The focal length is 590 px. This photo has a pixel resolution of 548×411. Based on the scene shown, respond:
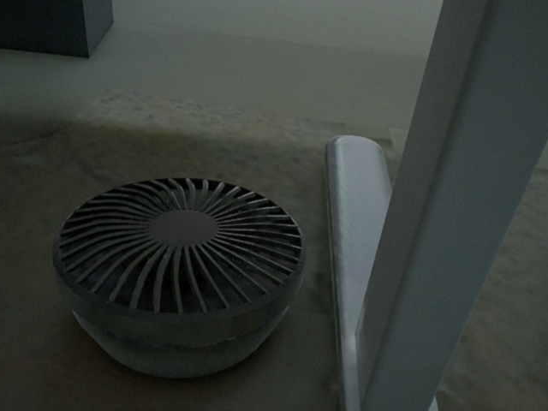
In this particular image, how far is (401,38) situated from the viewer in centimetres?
108.3

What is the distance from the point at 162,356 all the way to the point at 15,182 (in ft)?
1.065

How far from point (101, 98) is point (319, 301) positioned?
0.447 meters

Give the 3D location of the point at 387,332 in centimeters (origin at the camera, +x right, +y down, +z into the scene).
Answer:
(7.2, 8.1, 37.4)

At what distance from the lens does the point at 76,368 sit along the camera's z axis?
0.481 metres

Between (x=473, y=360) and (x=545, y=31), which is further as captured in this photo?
(x=473, y=360)

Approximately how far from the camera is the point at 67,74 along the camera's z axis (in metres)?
0.859

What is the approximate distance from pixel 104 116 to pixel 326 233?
34.5 centimetres

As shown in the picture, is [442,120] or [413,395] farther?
[413,395]

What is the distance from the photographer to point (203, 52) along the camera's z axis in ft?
3.141

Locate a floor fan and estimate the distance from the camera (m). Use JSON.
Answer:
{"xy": [227, 262], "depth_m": 0.456}

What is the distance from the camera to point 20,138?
72.5 cm

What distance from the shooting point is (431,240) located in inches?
12.65

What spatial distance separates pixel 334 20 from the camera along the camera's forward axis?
3.666 feet

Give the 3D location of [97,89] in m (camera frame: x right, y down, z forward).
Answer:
(-0.247, -0.162, 0.834)

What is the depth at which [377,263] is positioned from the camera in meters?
0.422

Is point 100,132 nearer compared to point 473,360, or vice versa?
point 473,360

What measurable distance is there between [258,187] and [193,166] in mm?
84
